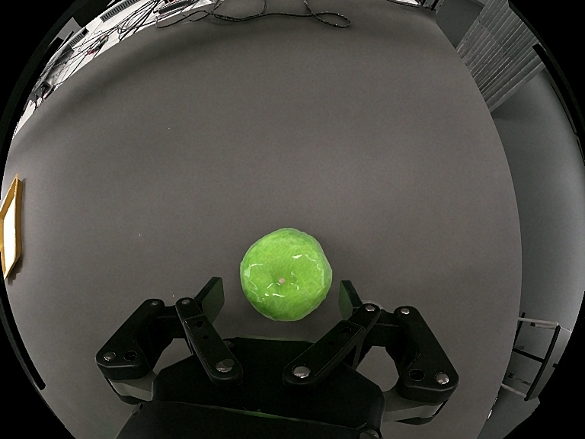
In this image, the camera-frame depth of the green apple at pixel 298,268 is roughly 13.6 cm.
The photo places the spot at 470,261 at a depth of 19.9 cm.
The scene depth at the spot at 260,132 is 22.5 cm.
